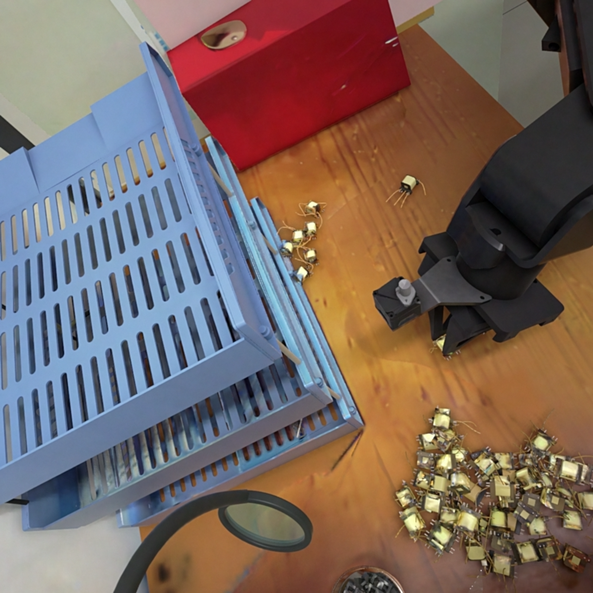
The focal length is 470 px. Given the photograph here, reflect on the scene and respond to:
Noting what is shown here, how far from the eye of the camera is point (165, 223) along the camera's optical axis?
54.0cm

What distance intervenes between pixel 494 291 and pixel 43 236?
38.7 cm

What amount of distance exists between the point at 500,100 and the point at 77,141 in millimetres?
1469

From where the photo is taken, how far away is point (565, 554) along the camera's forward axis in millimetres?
378

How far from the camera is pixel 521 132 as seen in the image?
11.52 inches

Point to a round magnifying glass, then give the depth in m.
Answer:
(256, 512), 0.273 m

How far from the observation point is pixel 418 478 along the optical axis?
432 mm

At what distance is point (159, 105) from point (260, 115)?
1.005 feet

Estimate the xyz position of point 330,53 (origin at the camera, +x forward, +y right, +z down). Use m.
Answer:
(0.591, 0.043, -0.308)

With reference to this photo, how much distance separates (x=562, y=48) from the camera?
319mm

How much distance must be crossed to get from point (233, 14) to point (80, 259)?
14.75 inches

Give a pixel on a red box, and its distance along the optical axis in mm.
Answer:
(342, 65), 609 mm

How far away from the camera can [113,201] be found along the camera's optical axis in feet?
1.346

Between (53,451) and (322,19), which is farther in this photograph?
(322,19)

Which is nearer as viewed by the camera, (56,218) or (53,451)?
(53,451)

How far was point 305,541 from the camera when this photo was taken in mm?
275

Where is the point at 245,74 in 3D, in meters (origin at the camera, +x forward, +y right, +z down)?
(0.580, -0.064, -0.276)

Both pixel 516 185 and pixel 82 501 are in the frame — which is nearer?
pixel 516 185

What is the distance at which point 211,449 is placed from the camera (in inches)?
14.45

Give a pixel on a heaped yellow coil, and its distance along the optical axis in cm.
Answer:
[463, 484], 40.6 cm
